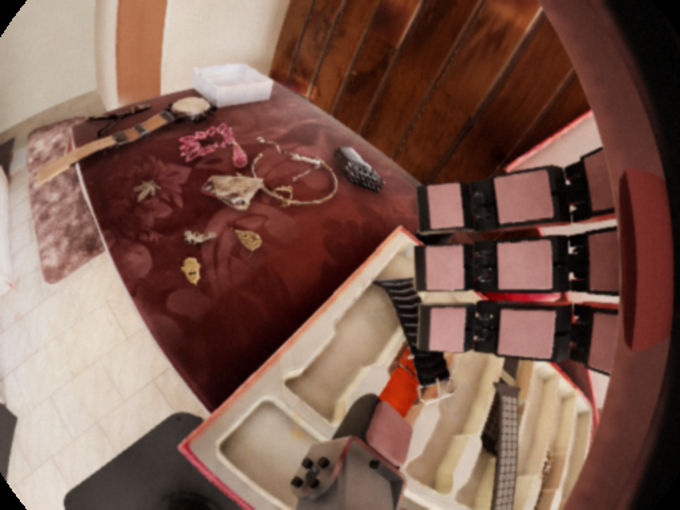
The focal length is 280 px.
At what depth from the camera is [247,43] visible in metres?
0.42

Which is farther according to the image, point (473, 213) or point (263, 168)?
point (263, 168)

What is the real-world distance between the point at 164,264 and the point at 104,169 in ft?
0.44

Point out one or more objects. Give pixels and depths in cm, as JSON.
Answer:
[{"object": "white box", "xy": [243, 80], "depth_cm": 35.8}, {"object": "black ribbed watch band", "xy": [408, 314], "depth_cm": 18.5}, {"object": "long dark watch band", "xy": [506, 498], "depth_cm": 11.4}, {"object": "pink jewelry", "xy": [238, 160], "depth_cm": 23.8}, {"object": "black brush nozzle", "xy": [353, 171], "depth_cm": 27.1}, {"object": "small clear plastic bag", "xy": [231, 189], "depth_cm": 21.5}]

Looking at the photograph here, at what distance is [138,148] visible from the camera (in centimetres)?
21.4

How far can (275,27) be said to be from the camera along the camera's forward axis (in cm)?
36.9

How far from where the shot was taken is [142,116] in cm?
24.4

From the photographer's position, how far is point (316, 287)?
197 mm

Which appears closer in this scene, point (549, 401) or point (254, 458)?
point (254, 458)

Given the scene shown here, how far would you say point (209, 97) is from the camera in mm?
294

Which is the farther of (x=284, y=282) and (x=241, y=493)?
(x=284, y=282)

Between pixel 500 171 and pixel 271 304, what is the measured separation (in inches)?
10.82

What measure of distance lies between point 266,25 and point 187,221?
0.44 meters

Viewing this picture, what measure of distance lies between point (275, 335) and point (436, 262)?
0.346 feet

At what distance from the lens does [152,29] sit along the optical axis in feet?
3.14

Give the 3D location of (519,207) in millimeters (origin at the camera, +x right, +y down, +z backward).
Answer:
(87, -23, -114)

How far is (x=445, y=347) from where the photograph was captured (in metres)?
0.13

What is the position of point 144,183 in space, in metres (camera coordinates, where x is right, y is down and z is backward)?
(-0.167, -0.061, -0.192)
